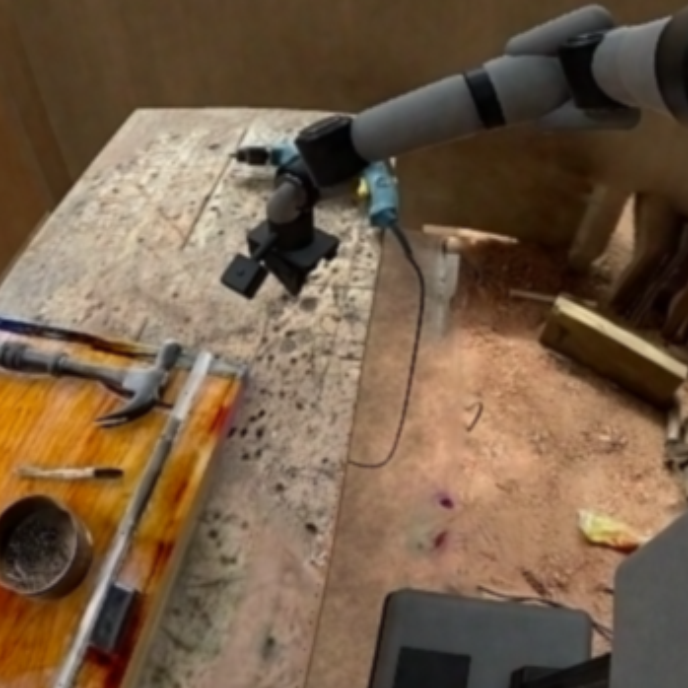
Guess how far the rusty nail can located at (x=30, y=505) is from the lens. Reply in plain English.

In this image, the depth of the rusty nail can located at (x=30, y=505) is roughly 21.4 in.

Which one's further back, point (x=48, y=424) or the grey metal strip located at (x=71, y=671)? Reply in plain English.

Looking at point (x=48, y=424) and the grey metal strip located at (x=71, y=671), the one further back is point (x=48, y=424).

Which lies at a shorter distance from the camera: point (x=651, y=582) or point (x=324, y=190)? Reply in plain English.

From the camera's viewpoint, the closer of point (x=651, y=582) and point (x=324, y=190) is point (x=651, y=582).

Could you tell me how far apart the rusty nail can located at (x=30, y=505) and the grey metal strip located at (x=71, y=671) really are? Reply in plain English.

The straight-line distance between the rusty nail can located at (x=30, y=505) and the grey metal strip located at (x=71, y=671) is 7.6 in.

Point (x=123, y=608) closer than point (x=129, y=519)?

yes

